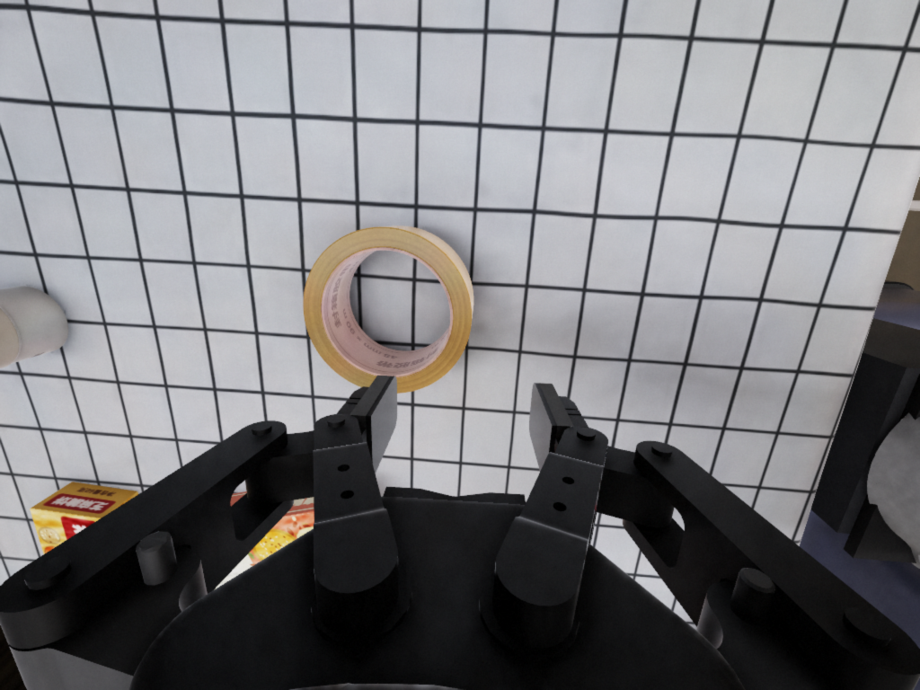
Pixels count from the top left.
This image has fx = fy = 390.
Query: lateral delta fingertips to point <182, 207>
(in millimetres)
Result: left 192 millimeters
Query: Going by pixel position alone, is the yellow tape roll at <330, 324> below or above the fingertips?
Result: above
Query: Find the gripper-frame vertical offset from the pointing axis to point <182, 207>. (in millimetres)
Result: up 79 millimeters
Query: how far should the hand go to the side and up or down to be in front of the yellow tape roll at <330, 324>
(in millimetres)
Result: left 83 millimeters; up 10 millimeters
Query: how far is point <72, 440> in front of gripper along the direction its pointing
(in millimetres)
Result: approximately 135 millimeters
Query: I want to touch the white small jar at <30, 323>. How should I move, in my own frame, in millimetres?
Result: left 298 millimeters; up 3 millimeters; forward 108 millimeters
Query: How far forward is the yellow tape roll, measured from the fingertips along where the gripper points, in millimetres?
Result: approximately 87 millimeters
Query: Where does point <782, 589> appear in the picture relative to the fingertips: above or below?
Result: below
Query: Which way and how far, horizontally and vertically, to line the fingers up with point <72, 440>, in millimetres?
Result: left 328 millimeters; down 103 millimeters
